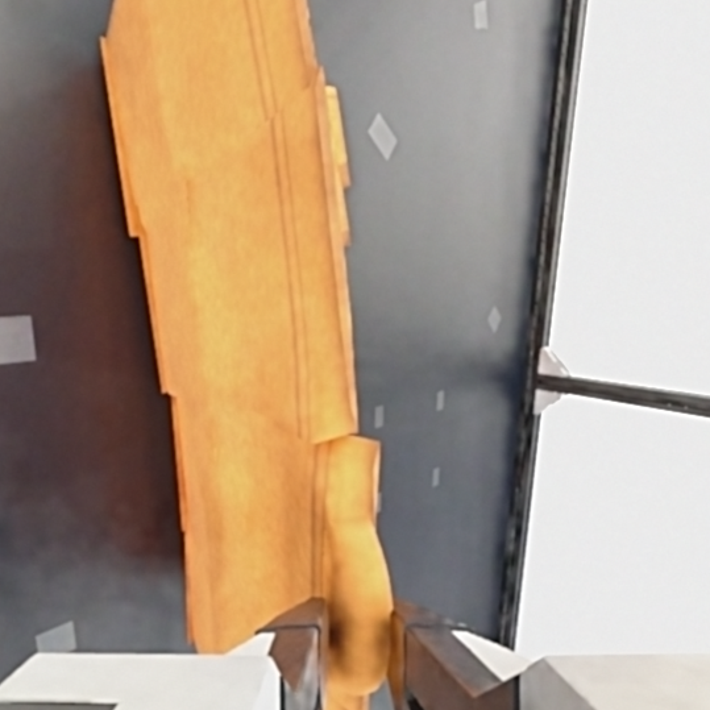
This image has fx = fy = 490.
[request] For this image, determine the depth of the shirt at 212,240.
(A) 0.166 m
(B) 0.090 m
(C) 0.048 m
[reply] A
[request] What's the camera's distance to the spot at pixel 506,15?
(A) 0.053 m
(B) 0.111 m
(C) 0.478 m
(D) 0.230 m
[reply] C
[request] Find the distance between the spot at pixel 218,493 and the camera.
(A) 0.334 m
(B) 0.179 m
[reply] B
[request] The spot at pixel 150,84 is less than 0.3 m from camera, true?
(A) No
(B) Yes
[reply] B
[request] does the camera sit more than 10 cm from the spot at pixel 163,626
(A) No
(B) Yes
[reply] B
